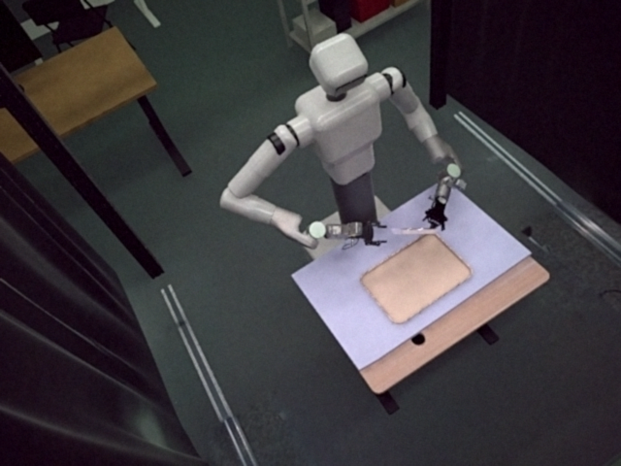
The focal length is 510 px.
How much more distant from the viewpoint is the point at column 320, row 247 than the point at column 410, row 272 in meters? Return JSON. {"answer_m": 0.58}
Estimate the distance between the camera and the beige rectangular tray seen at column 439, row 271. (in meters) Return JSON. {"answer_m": 1.99}
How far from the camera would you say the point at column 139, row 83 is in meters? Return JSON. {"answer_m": 2.81}
